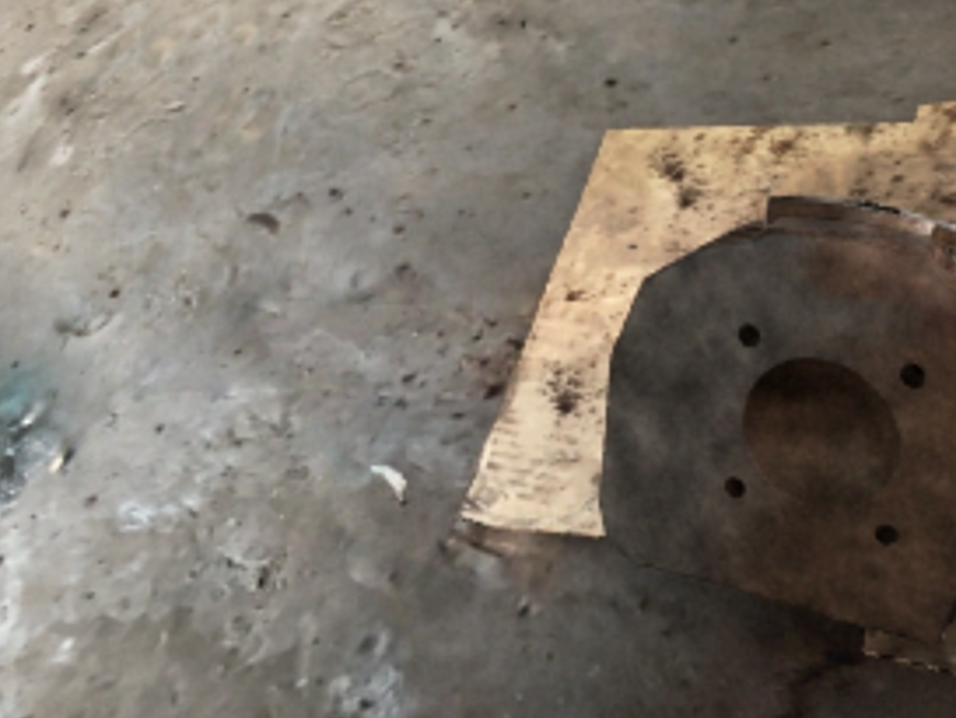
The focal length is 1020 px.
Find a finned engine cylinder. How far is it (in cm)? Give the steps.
Location: (898, 432)
Opposite edges: (774, 598), (882, 204)
Span in the image = √((882 − 774)² + (598 − 204)²) = 409 px
True span ≈ 17.4 cm
Distance from the camera = focal length × true span / span in the image = 1020 × 17.4 / 409 = 43.4 cm
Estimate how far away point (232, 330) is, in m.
0.72
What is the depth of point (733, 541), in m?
0.46
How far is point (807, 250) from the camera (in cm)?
39.5
